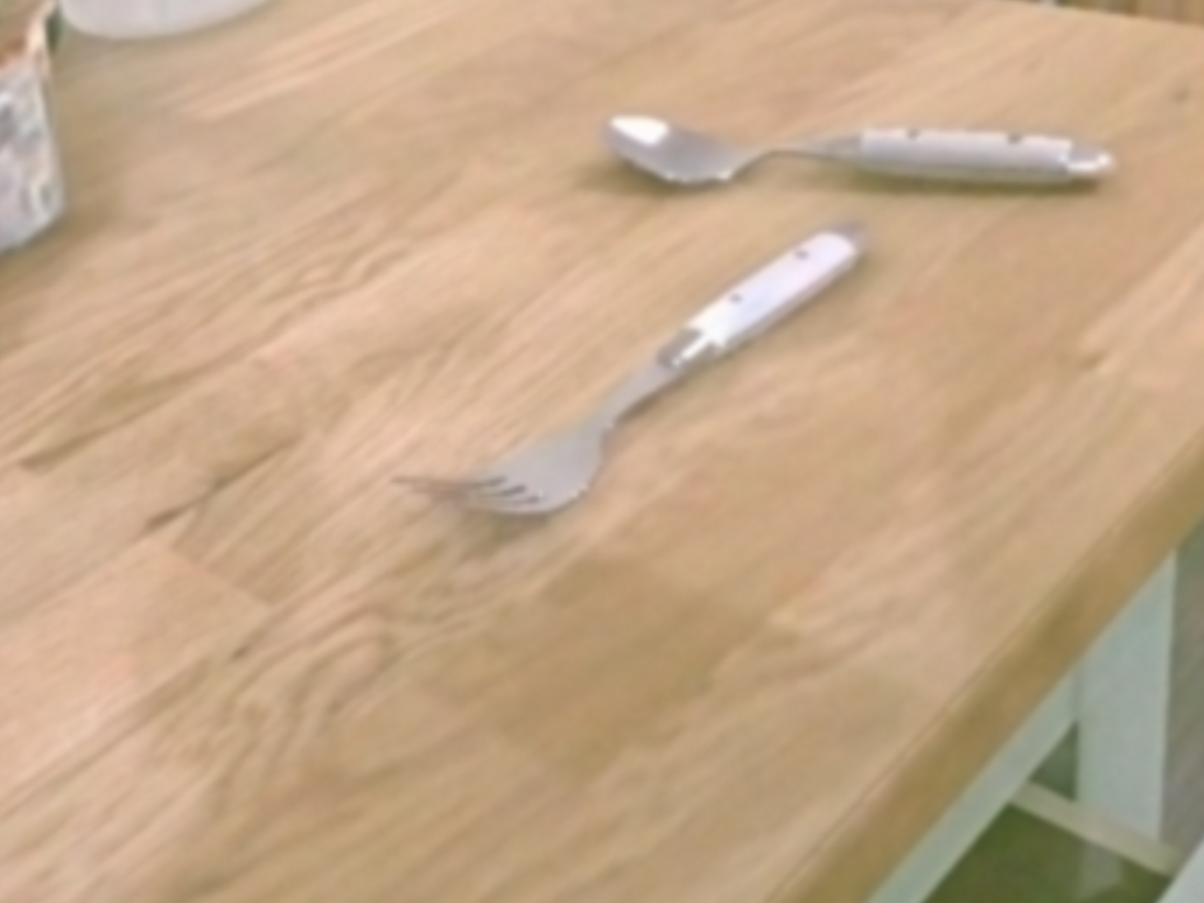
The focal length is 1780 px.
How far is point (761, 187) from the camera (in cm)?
60.7
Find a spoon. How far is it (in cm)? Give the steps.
Position in the image: (957, 152)
Edge pixels: (612, 148), (1112, 168)
Size in pixels = sqrt((1112 - 612)**2 + (168 - 148)**2) = 500 px
Real size ~ 16.3 cm
Distance from the camera = focal length * real size / size in pixels = 1780 * 16.3 / 500 = 58.0 cm
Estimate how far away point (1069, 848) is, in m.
0.475
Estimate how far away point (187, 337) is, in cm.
57.1
